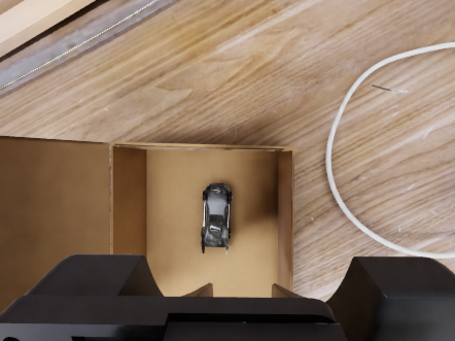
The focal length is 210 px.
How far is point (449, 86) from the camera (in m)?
0.223
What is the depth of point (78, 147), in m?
0.143
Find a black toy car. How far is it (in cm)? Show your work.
Pixel: (217, 236)
Opposite edges: (215, 247), (217, 182)
Apparent size = sqrt((217 - 215)^2 + (247 - 182)^2) = 65 px
Physical size: about 6.4 cm
Distance from the camera = focal length * physical size / apparent size = 210 * 6.4 / 65 = 20.7 cm
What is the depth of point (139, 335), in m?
0.035
